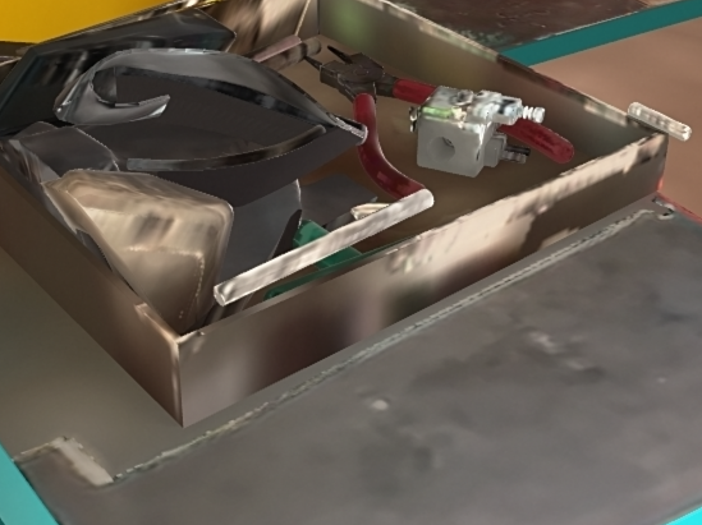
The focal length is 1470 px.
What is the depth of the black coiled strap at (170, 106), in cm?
65.3
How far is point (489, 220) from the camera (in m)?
0.625
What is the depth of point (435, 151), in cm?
71.8
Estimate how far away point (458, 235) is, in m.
0.616
